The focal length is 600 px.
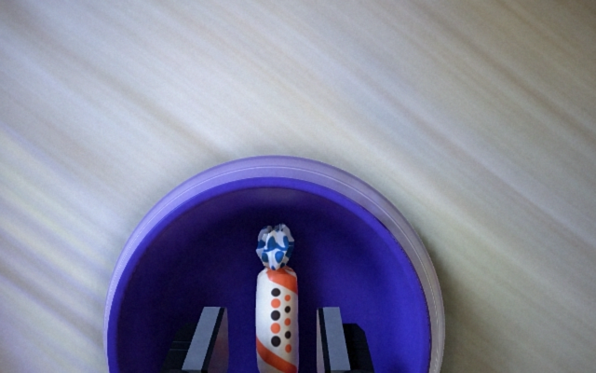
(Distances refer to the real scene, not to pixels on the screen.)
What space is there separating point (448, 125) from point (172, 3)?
114 mm

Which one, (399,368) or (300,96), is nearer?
(399,368)

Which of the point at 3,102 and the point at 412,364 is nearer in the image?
the point at 412,364

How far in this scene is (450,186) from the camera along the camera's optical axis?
223mm

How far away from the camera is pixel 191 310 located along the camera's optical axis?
0.705ft

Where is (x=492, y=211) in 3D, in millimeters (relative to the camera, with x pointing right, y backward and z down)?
(72, -222, 9)

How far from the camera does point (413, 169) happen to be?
0.734 feet

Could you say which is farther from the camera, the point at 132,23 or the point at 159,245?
the point at 132,23

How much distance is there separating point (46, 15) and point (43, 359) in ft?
0.421

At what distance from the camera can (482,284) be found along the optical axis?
0.220 meters

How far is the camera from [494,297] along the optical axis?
21.9 cm

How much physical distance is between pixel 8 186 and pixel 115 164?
0.132 feet

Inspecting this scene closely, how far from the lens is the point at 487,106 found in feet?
0.740

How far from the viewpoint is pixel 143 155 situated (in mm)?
225

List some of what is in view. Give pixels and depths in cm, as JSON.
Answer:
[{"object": "candy", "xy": [278, 351], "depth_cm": 19.7}]

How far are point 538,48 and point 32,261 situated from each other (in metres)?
0.205

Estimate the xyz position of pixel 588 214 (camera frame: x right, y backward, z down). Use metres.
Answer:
(0.107, -0.222, 0.010)

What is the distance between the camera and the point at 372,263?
0.210m
